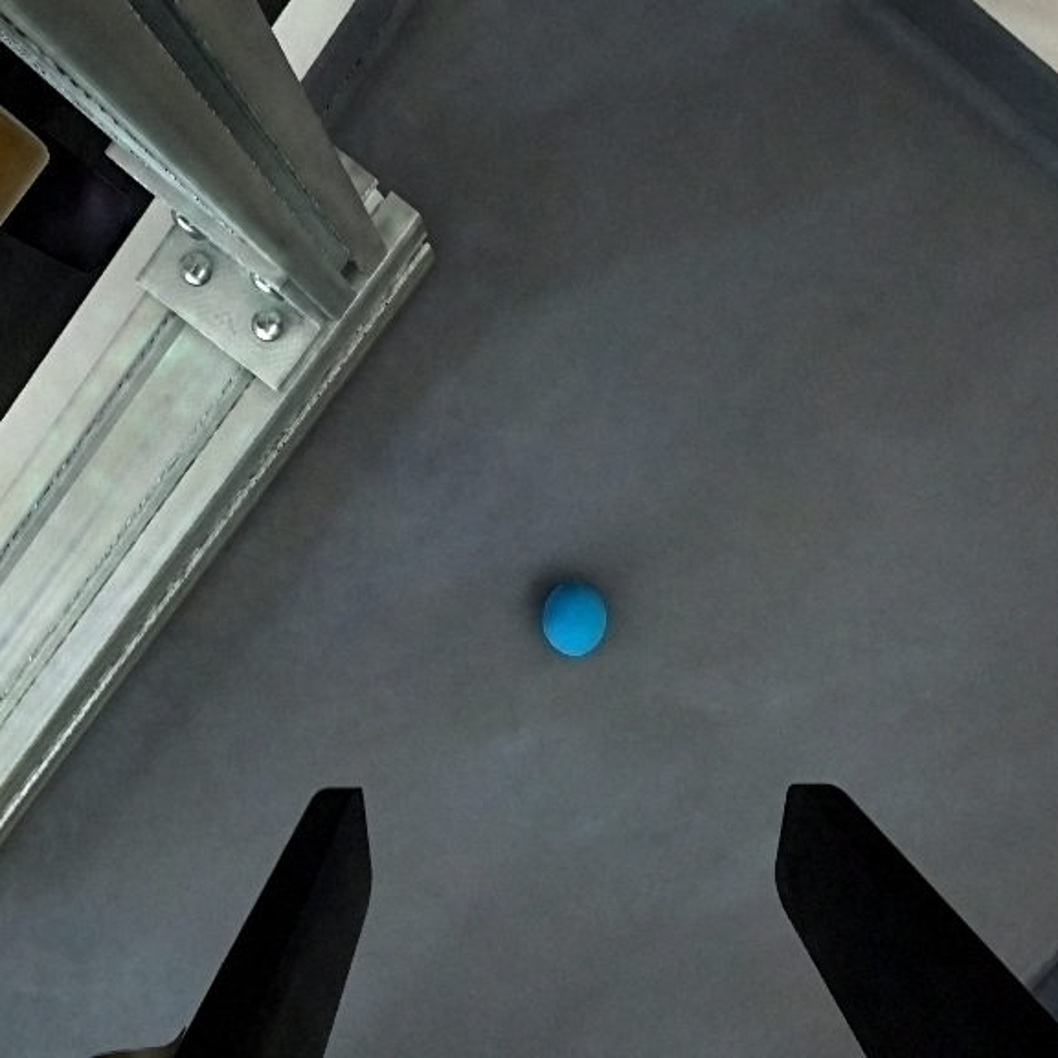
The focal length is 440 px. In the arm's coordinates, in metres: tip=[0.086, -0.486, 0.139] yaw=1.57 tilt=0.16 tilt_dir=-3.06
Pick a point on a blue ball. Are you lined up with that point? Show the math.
Blue ball: pixel (583, 618)
Going straight down, the gripper lands at: (534, 594)
Gap right in the image ≈ 0.022 m
Gap up in the image ≈ -0.005 m
Image right, in the arm's axes = (cos(yaw), sin(yaw)) = (cos(1.57), sin(1.57)) = (0.001, 1.000)
Image up, in the arm's axes = (-sin(yaw), cos(yaw)) = (-1.000, 0.001)
Move = gap right × image right + gap up × image up = 0.022 × (0.001, 1.000) + (-0.005) × (-1.000, 0.001) = (0.005, 0.022) m
New position = tip + move = (0.086, -0.486) + (0.005, 0.022) = (0.091, -0.464) m
Distance to move = √(0.005² + 0.022²) = 0.023 m
Lined up (within 0.02 m)? 0.023 ≥ 0.02, so no
